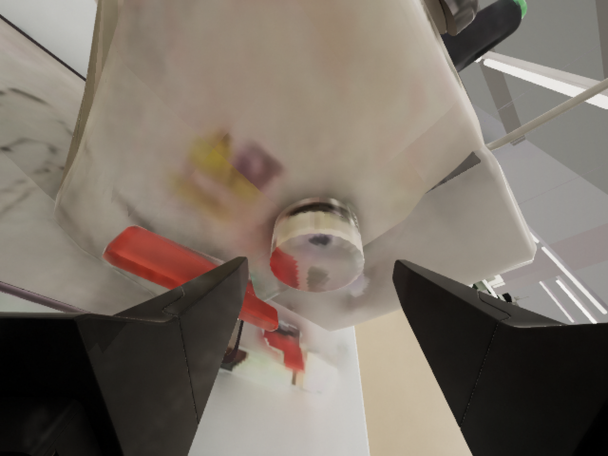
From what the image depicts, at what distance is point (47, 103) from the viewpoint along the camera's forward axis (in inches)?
7.27

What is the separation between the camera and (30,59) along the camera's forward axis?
0.191 m

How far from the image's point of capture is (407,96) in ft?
0.316

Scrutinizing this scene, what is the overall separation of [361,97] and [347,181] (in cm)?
3.6

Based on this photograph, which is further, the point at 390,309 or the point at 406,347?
the point at 406,347

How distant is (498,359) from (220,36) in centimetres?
12.4

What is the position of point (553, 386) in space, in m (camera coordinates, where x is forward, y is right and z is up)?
(0.046, 0.047, -0.030)

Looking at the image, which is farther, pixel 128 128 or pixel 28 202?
pixel 28 202

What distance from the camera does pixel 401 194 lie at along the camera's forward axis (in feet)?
0.402

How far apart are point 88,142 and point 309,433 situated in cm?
26.0

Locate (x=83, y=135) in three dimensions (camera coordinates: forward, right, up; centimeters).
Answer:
(12.9, -11.5, 4.8)

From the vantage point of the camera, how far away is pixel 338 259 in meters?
0.111

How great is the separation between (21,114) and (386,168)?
0.242 meters

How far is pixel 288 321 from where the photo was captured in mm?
258

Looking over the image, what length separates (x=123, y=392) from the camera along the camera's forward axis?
42mm

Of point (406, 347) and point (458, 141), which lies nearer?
point (458, 141)

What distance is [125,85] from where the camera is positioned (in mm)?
98
